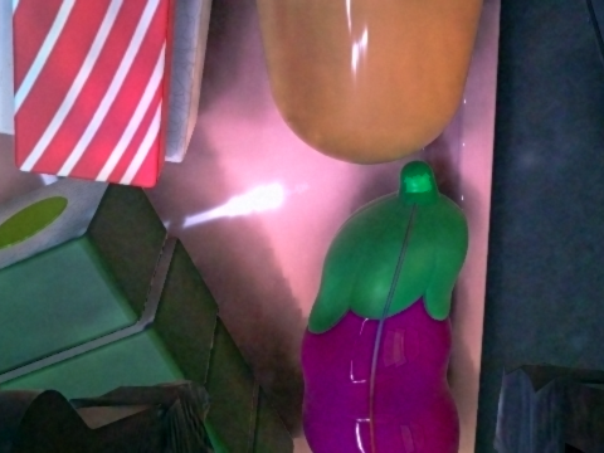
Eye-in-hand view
1. I want to know how far the purple eggplant at 366,399 is from the camera. Answer in centimetres. Return JSON.
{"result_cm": 18.8}
2. I want to know how far the spot at pixel 564,324 is from the camera. Answer in centimetres. Return JSON.
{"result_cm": 22.0}
3. I want to know how far the spot at pixel 199,380 is from the camera. Answer in centimetres. Return JSON.
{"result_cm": 18.6}
4. I want to know how far the spot at pixel 524,247 is from the camera. Answer in centimetres. Return JSON.
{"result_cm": 21.0}
5. I want to know how far the spot at pixel 224,318 is from the camera. Answer in centimetres. Return JSON.
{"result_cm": 21.8}
6. I want to know how far the spot at pixel 508,128 is from the camera. Answer in centimetres. Return JSON.
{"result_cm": 19.6}
